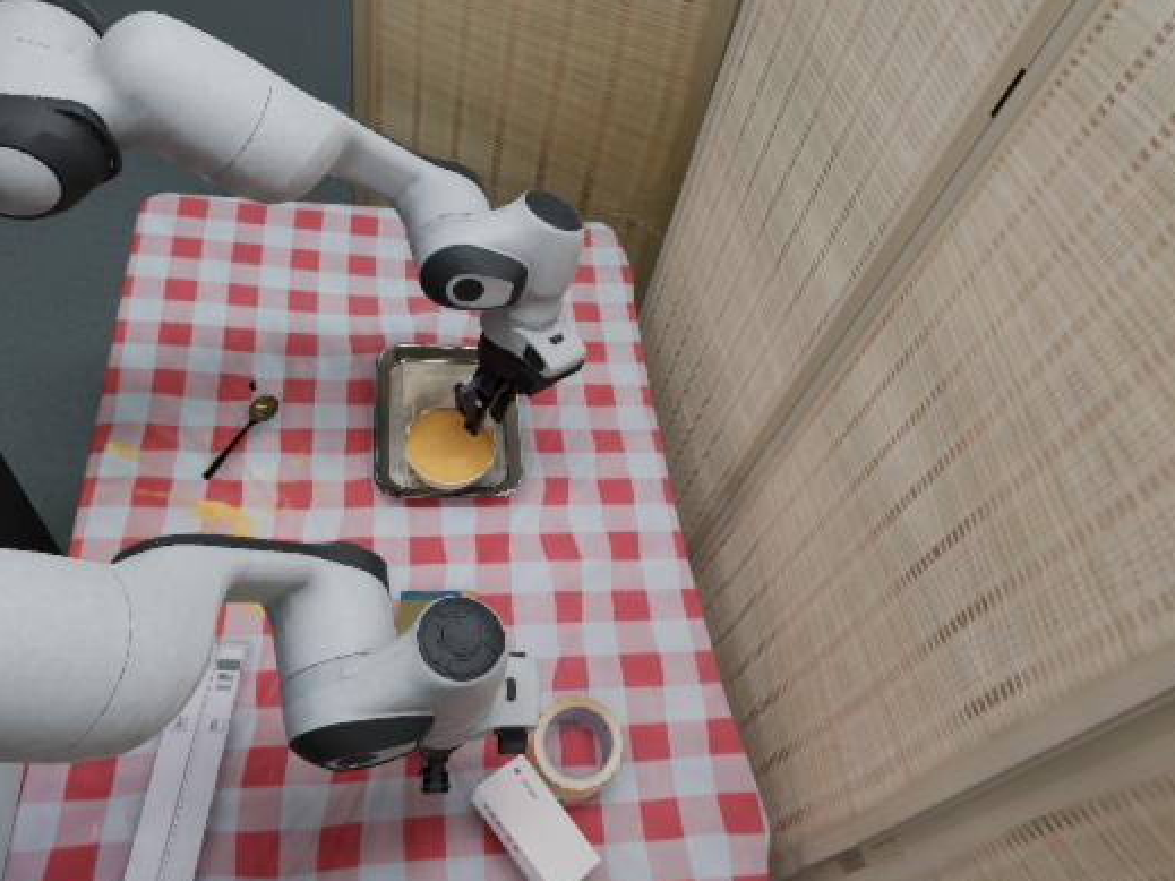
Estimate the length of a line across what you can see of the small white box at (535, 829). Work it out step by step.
Physical span: about 7.8 cm
Endpoints: (507, 851), (563, 809)
Span in pixels = sqrt((563 - 507)^2 + (851 - 809)^2) = 70 px
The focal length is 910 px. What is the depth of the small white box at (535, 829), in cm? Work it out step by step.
Distance = focal length * physical span / span in pixels = 910 * 7.8 / 70 = 101.4 cm
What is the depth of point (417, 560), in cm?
115.2
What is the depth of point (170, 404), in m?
1.19
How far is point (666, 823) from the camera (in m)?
1.05
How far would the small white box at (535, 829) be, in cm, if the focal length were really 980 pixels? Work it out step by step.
Distance = focal length * physical span / span in pixels = 980 * 7.8 / 70 = 109.2 cm
